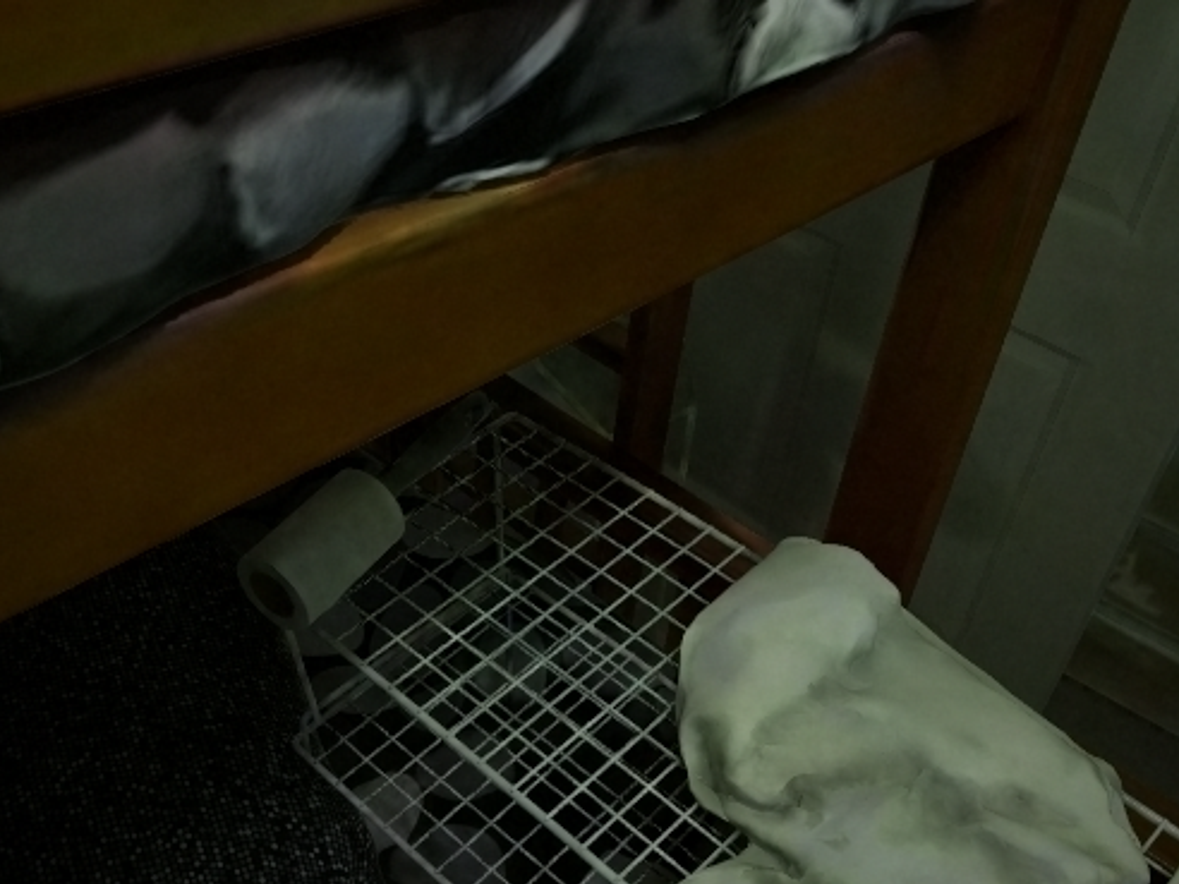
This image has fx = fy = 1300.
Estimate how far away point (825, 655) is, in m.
0.735
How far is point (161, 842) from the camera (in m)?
0.979
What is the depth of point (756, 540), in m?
1.233
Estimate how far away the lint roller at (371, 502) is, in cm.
86.7
